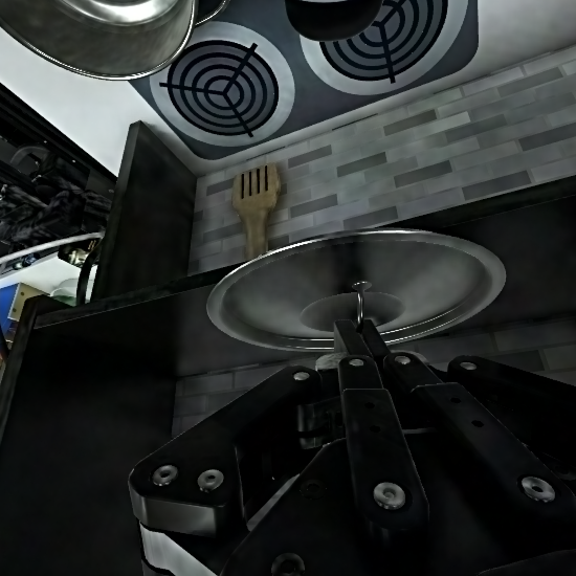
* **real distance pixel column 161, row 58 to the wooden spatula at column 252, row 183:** 13.3 centimetres
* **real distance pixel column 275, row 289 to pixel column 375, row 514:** 9.5 centimetres
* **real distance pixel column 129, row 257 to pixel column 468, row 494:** 28.3 centimetres
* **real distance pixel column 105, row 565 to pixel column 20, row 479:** 7.8 centimetres
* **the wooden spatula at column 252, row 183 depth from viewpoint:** 36.2 centimetres
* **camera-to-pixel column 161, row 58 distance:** 24.9 centimetres
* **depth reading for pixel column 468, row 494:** 7.8 centimetres
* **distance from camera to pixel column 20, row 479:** 20.6 centimetres
